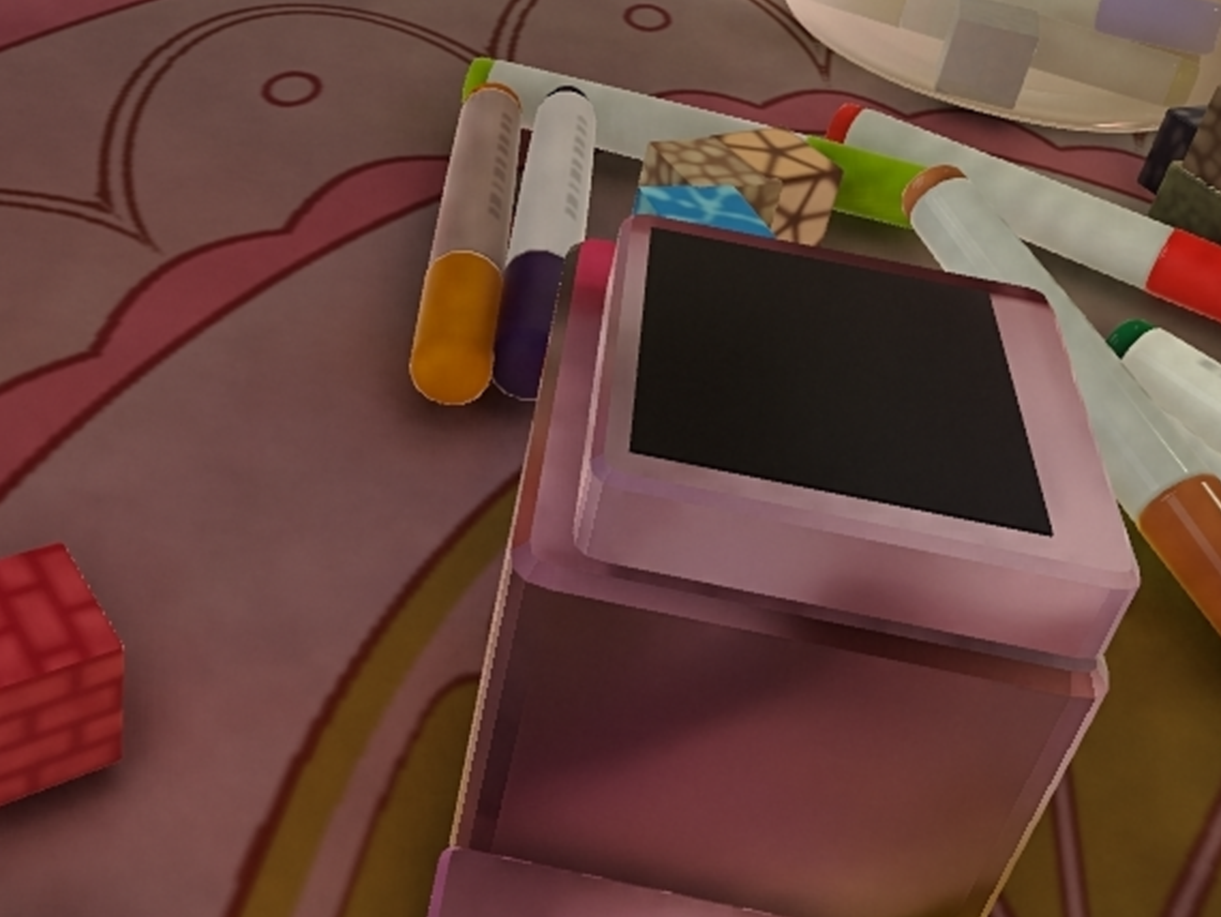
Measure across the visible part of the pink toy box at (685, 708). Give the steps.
Physical size: about 5.2 cm
Endpoints: (484, 666), (1055, 786)
Size in pixels = sqrt((1055 - 484)^2 + (786 - 666)^2) = 583 px
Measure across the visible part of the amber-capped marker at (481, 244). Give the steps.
Physical size: about 1.3 cm
Endpoints: (434, 237), (507, 249)
Size in pixels = sqrt((507 - 434)^2 + (249 - 237)^2) = 74 px
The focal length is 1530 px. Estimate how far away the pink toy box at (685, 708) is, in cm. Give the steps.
Distance = focal length * physical size / size in pixels = 1530 * 5.2 / 583 = 13.6 cm
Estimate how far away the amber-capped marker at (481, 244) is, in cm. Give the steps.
Distance = focal length * physical size / size in pixels = 1530 * 1.3 / 74 = 26.9 cm
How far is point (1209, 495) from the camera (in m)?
0.229
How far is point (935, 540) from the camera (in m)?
0.125
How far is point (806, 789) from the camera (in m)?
0.141
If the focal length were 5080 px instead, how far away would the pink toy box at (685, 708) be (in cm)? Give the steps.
Distance = focal length * physical size / size in pixels = 5080 * 5.2 / 583 = 45.3 cm
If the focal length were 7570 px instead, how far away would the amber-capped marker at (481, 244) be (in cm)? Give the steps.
Distance = focal length * physical size / size in pixels = 7570 * 1.3 / 74 = 133.0 cm
